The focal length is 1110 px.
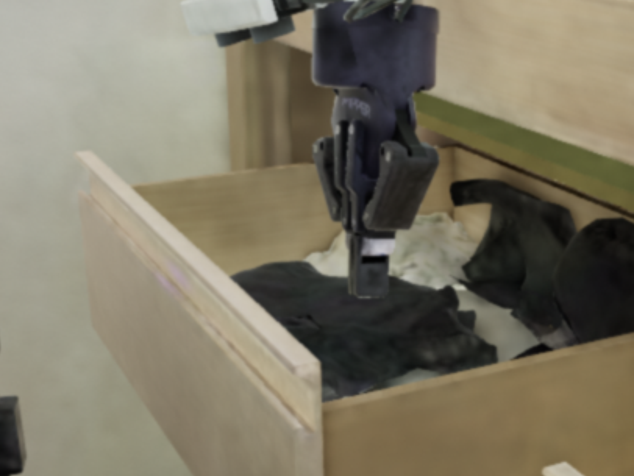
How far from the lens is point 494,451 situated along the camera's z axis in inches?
29.89

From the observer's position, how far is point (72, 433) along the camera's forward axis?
1.544 metres

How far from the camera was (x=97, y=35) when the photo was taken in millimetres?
1408

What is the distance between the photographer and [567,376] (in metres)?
0.768

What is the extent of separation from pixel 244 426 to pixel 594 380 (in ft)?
0.824

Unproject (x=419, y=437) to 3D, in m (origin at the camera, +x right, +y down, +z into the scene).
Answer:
(0.068, 0.133, 0.729)

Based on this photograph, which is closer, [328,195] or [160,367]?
[328,195]

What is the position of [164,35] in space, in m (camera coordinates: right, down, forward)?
(-0.194, -0.259, 1.444)

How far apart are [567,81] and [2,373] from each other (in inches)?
37.24

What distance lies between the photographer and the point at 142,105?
1.457 metres

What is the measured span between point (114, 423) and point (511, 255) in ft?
2.105

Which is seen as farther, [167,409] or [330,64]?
[167,409]

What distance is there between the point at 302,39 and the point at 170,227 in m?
0.383

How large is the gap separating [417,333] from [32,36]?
2.086 feet

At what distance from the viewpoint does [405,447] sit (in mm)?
726

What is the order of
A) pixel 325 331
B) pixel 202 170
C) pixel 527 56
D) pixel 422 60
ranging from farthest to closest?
pixel 202 170
pixel 325 331
pixel 527 56
pixel 422 60

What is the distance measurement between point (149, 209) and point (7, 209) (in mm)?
498

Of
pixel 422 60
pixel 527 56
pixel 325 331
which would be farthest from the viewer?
pixel 325 331

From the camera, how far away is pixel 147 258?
1.010 meters

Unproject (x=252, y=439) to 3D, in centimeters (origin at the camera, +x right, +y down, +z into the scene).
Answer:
(-4.5, 13.9, 76.3)

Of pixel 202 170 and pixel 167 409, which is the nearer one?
pixel 167 409

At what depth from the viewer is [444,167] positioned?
1365 millimetres

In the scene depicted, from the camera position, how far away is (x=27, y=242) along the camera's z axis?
1443 millimetres
